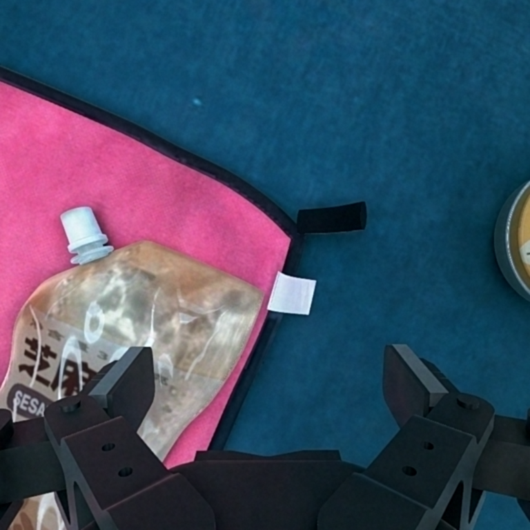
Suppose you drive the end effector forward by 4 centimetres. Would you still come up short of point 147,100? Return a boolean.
true
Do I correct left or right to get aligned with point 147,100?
left
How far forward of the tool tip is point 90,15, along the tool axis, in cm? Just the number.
9.3
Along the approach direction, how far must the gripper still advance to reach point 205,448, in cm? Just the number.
3.6
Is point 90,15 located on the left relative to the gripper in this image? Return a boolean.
true
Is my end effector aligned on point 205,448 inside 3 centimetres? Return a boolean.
false
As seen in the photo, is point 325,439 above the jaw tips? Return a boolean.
false
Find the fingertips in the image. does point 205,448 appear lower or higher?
lower
